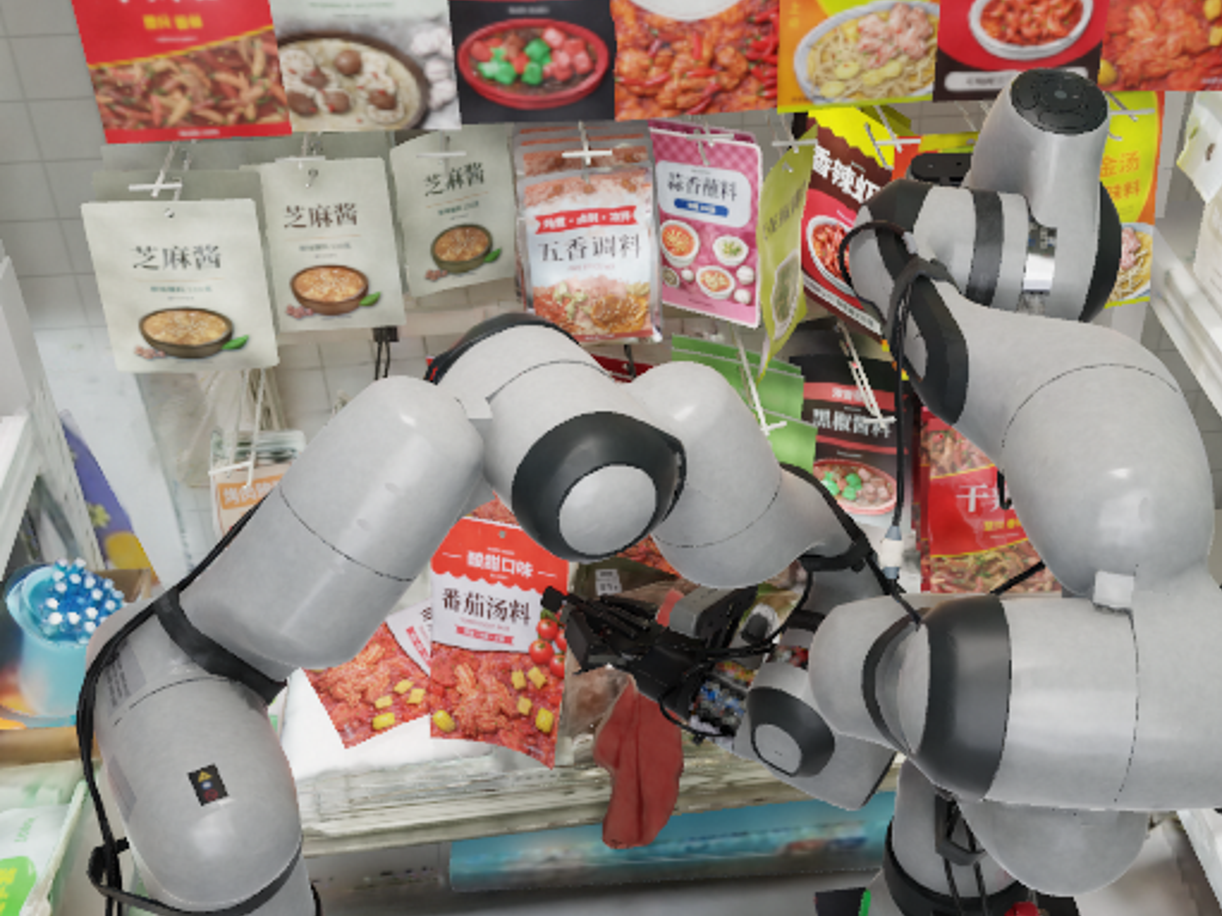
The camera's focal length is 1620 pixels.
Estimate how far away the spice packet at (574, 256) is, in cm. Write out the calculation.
True span ≈ 12.2 cm
Edge pixels: (521, 260), (657, 251)
Span in pixels = √((657 - 521)² + (260 - 251)²) = 136 px
Distance from the camera = focal length × true span / span in pixels = 1620 × 12.2 / 136 = 145.3 cm
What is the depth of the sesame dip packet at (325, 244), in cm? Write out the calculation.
True span ≈ 11.2 cm
Edge pixels: (270, 252), (394, 235)
Span in pixels = √((394 - 270)² + (252 - 235)²) = 125 px
Distance from the camera = focal length × true span / span in pixels = 1620 × 11.2 / 125 = 145.2 cm
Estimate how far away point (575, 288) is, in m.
1.48
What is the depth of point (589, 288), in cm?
147.8
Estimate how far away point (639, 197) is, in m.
1.44
